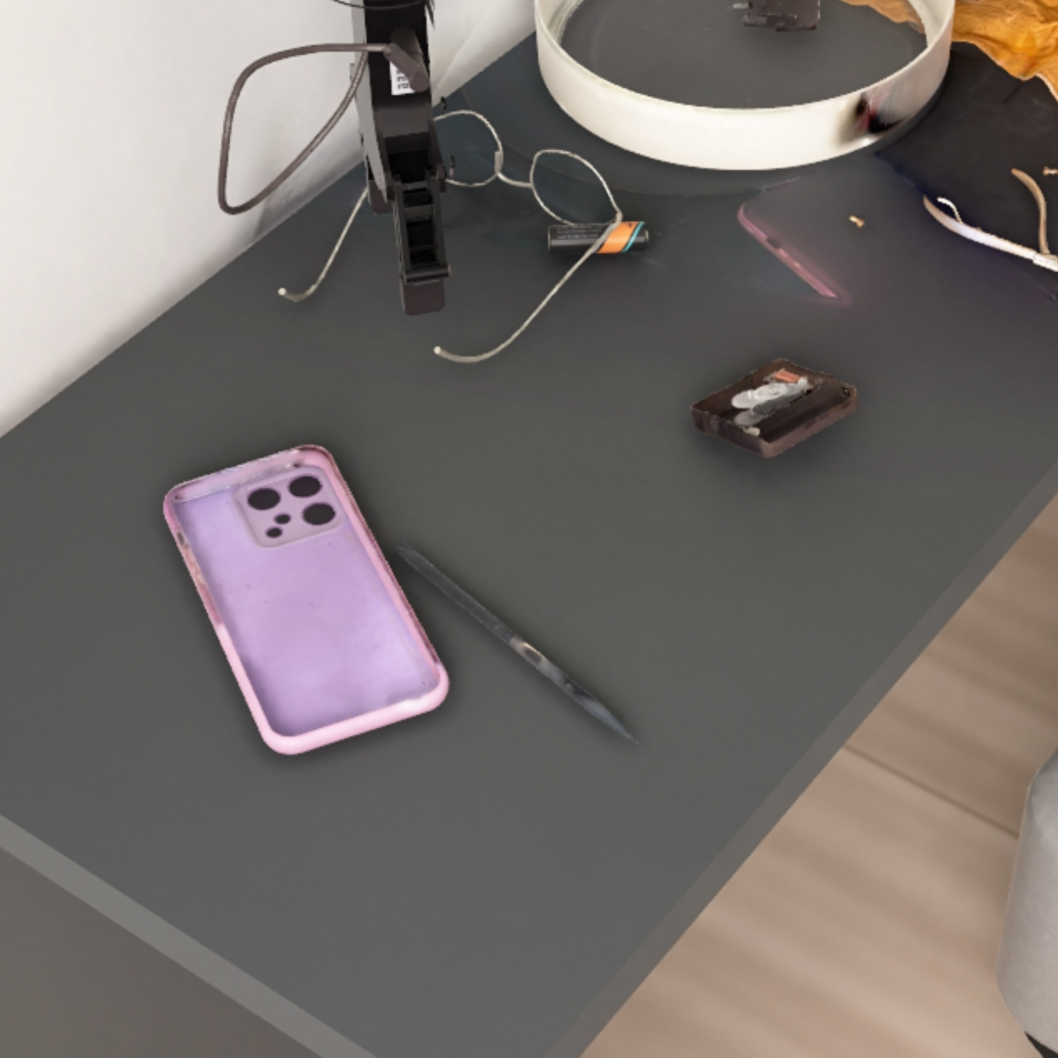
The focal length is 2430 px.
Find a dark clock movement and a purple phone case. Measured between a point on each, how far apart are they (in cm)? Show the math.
Dark clock movement: pixel (748, 404), depth ≈ 107.0 cm
Purple phone case: pixel (335, 612), depth ≈ 101.1 cm
Difference across the image ≈ 19.8 cm
Depth difference = 107.0 − 101.1 = 5.9 cm
Total distance = √(difference across the image² + depth difference²) = √(19.8² + 5.9²) = 20.7 cm
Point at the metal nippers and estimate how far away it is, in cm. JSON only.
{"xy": [1030, 254], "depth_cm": 116.8}
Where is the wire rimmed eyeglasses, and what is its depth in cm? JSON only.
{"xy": [560, 170], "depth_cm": 117.9}
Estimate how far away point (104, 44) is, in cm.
108.3
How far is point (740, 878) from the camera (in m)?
1.781
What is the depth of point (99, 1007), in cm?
102.9
